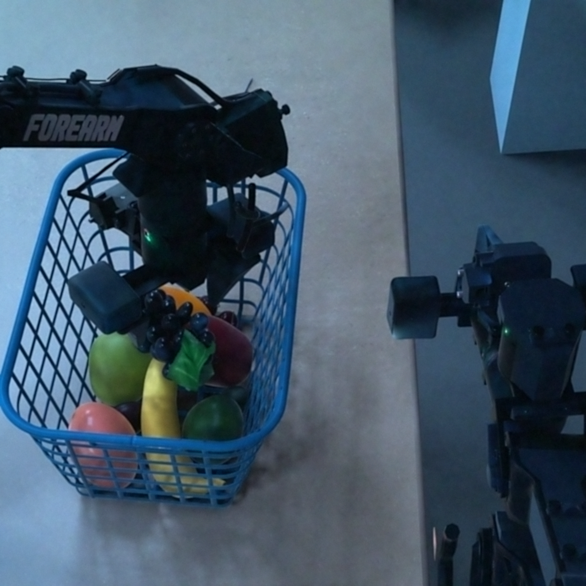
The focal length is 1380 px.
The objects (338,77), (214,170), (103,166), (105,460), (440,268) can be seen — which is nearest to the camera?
(214,170)

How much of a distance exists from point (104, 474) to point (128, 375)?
11.2 centimetres

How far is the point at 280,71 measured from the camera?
1697 mm

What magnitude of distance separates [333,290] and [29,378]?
329 millimetres

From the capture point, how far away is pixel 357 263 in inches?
58.70

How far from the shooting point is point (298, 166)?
1587 mm

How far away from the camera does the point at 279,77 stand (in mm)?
1689

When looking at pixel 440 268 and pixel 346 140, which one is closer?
pixel 346 140

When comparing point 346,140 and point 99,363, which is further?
point 346,140

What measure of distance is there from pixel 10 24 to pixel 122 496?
2.415ft

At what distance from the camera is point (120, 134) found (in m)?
1.030

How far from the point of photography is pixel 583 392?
1.020 meters

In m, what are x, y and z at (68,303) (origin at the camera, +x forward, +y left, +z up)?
(1.444, 0.235, -0.011)

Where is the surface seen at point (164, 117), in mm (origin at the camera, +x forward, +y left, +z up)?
(1039, 97, 132)

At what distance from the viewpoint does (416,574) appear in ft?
4.084

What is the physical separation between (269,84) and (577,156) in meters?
1.465

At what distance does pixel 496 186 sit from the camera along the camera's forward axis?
292.7cm

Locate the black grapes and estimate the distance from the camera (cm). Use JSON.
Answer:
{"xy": [189, 346], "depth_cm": 126.6}

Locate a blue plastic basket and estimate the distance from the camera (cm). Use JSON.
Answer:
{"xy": [19, 421], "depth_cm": 112.8}
